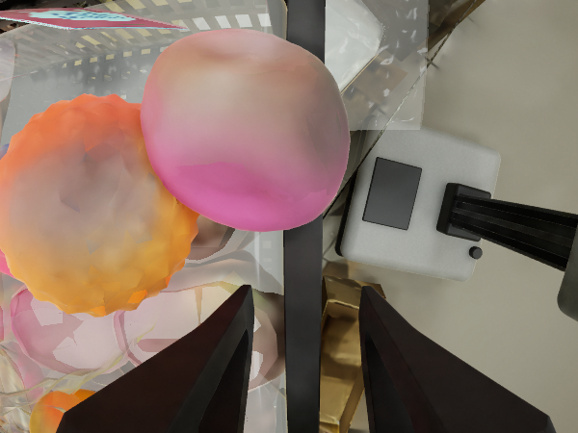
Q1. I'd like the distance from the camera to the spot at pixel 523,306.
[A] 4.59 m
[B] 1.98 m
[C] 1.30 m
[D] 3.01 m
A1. C

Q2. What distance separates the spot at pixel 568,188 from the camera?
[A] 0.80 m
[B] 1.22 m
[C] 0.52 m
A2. B

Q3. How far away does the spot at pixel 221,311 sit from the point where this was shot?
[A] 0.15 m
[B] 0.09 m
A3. B

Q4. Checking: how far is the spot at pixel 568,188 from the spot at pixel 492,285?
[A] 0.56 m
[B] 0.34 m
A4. A

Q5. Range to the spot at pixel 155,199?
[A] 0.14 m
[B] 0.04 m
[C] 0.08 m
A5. C

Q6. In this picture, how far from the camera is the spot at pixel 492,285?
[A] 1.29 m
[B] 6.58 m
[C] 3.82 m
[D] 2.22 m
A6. A

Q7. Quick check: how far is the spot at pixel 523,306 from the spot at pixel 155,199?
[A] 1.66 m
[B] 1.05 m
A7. A

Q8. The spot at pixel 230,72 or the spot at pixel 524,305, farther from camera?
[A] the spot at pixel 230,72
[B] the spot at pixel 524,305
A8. B

